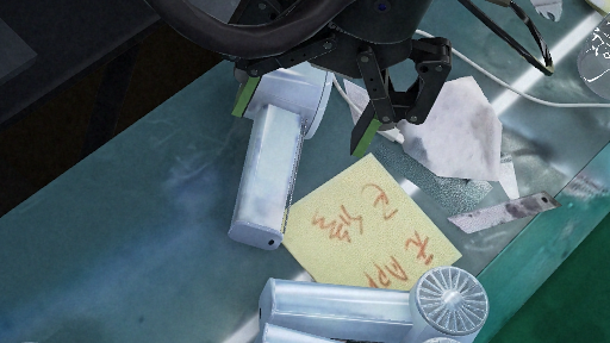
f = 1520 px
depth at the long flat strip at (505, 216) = 1188 mm
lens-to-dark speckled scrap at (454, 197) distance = 1182 mm
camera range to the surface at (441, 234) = 1155 mm
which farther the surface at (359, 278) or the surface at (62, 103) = the surface at (62, 103)
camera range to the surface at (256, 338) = 1032 mm
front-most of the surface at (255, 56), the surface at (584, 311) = the surface at (255, 56)
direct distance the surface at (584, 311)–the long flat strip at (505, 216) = 99 mm
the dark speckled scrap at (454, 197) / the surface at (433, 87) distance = 188 mm
